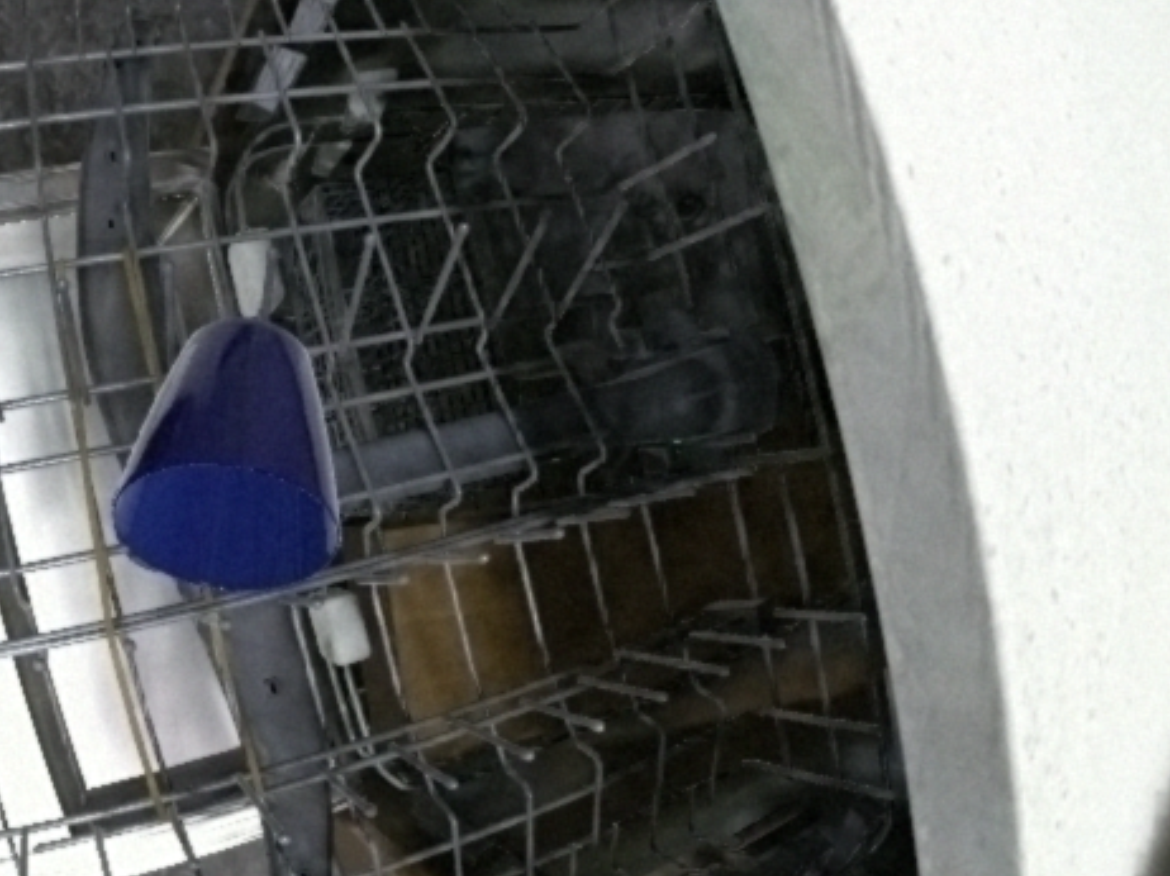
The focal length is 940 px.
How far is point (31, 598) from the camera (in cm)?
64.6
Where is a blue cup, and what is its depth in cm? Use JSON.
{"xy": [236, 500], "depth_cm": 34.6}
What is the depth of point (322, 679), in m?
0.71
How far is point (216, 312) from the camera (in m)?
0.73
